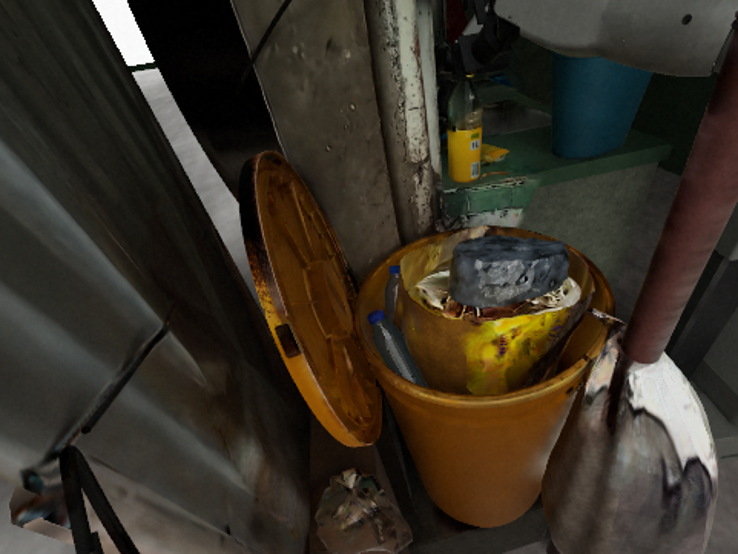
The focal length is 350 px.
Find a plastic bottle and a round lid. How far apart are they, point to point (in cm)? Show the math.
Plastic bottle: at (465, 125), depth: about 85.1 cm
Round lid: at (352, 399), depth: about 51.5 cm
Offset across the image: about 61.9 cm
Depth offset = 85.1 - 51.5 = 33.6 cm
Total distance = sqrt(offset across the image^2 + depth offset^2) = sqrt(61.9^2 + 33.6^2) = 70.4 cm
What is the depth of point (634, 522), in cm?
48.2
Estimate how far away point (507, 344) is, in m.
0.509
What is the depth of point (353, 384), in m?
0.546
